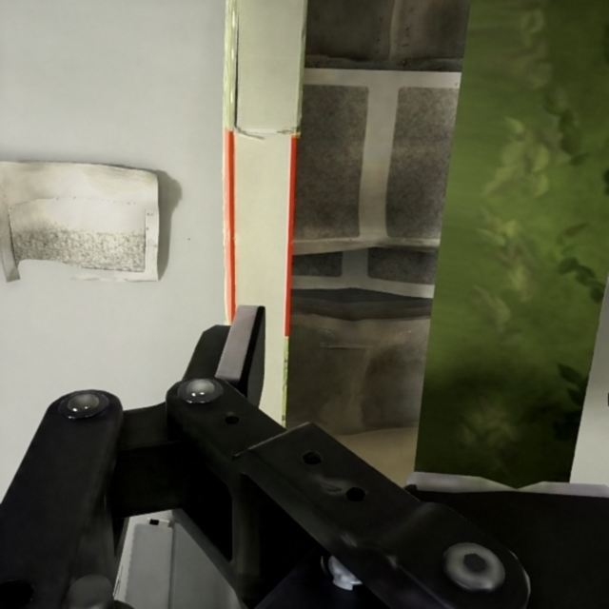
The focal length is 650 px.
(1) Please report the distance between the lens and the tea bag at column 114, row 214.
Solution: Roughly 32.1 centimeters.
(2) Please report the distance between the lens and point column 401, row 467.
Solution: Roughly 31.2 centimeters.
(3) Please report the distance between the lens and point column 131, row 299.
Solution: Roughly 34.7 centimeters.
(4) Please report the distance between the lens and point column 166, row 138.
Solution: Roughly 31.6 centimeters.
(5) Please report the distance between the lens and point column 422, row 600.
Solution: Roughly 6.8 centimeters.
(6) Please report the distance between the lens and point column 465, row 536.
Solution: Roughly 7.3 centimeters.
